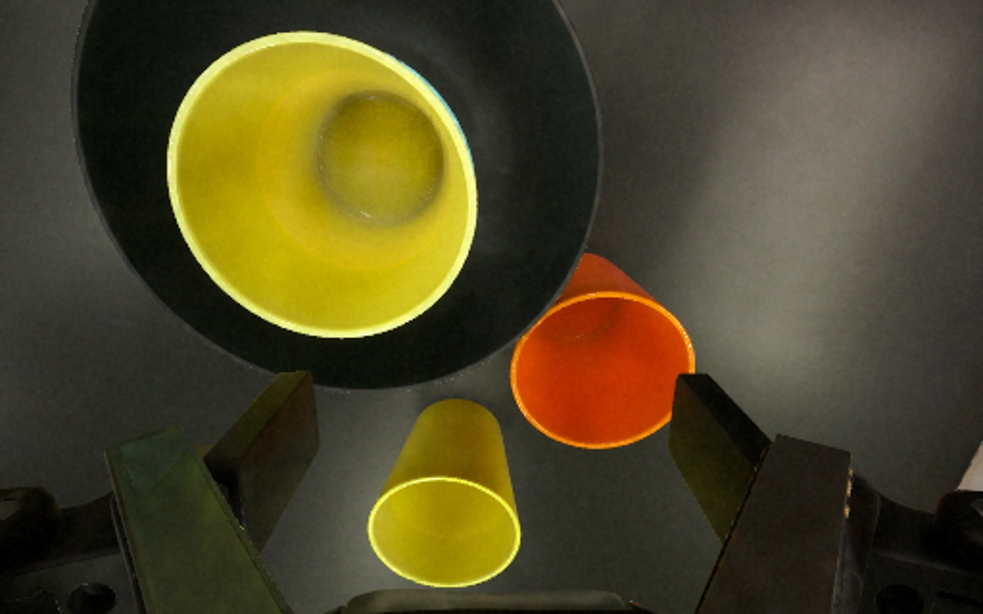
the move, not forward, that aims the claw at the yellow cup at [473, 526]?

1.1 centimetres to the left and 15.5 centimetres down.

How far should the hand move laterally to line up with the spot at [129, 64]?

12.0 centimetres to the left.

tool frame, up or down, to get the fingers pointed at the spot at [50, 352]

Down.

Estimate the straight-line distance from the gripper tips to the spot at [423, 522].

19.9 centimetres.

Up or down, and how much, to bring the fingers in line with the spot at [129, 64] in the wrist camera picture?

8.5 centimetres up.

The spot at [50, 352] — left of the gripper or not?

Yes.

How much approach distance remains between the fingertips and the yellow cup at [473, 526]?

12.1 centimetres.

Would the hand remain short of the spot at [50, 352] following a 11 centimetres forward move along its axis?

Yes.

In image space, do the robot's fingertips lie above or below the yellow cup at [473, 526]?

Above.

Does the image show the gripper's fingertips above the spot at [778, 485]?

Yes.

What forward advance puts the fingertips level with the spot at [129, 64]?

6.3 centimetres.

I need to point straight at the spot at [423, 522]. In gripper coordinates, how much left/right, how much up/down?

4.1 centimetres to the left and 15.3 centimetres down.

